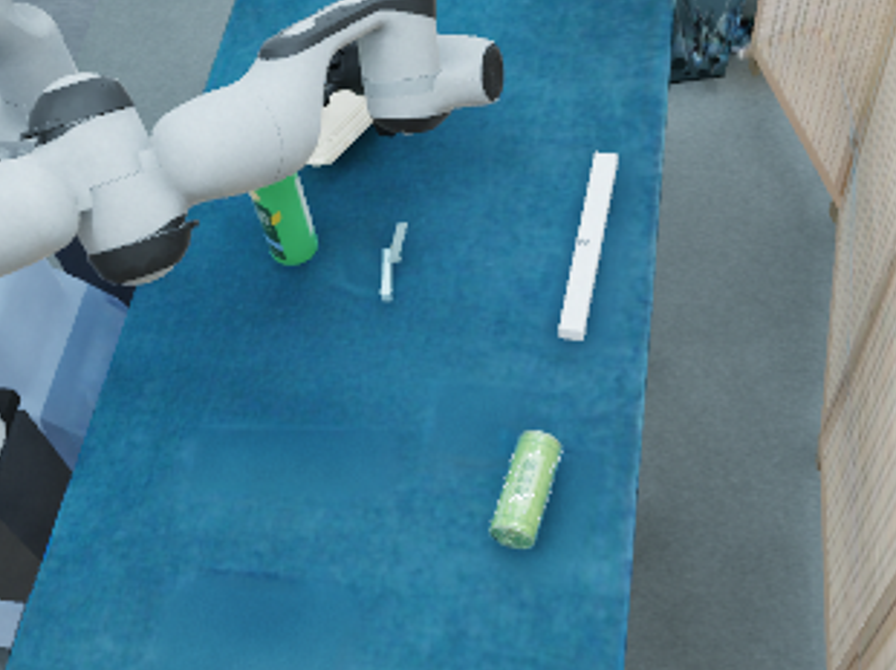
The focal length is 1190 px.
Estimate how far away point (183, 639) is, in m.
1.374
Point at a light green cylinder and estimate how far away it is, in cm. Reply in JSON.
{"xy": [510, 512], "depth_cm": 136.4}
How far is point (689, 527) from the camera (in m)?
2.170
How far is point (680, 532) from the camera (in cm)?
216.6
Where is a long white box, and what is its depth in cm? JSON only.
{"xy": [593, 246], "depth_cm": 159.1}
